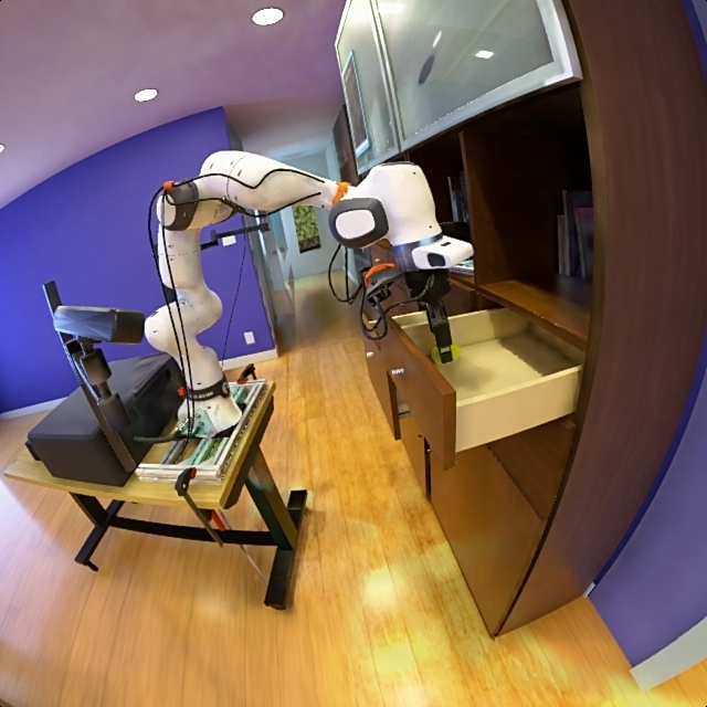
What distance is the cabinet door at <489, 547> from the camera at? Answer in m. Answer in a sentence. The z-distance from the camera to the cabinet door at <489, 547> is 0.80 meters.
What distance is the spot at pixel <633, 173> from the camera at? Answer in m. Answer in a sentence. The z-distance from the camera to the spot at pixel <633, 173> is 0.28 meters.
What distance is the spot at pixel <171, 550> from the camera at? Answer in m. Answer in a sentence. The z-distance from the camera to the spot at pixel <171, 550> is 1.34 meters.
What distance is the spot at pixel <647, 447> from the camera at? Answer in m. Answer in a sentence. The z-distance from the camera to the spot at pixel <647, 447> is 0.51 meters.
What distance is the spot at pixel <333, 228> from the camera at? Answer in m. Answer in a sentence. The z-distance from the camera to the spot at pixel <333, 228> is 0.54 meters.
What distance is the spot at pixel <418, 224> from the camera at? Answer in m. Answer in a sentence. The z-distance from the camera to the spot at pixel <418, 224> is 0.49 meters.
Estimate, in the real 3D scene, the distance from the spot at pixel <333, 228> to the cabinet door at <489, 547>. Answer in m. Answer in a sentence. The distance from the spot at pixel <333, 228> to the cabinet door at <489, 547> is 0.89 meters.
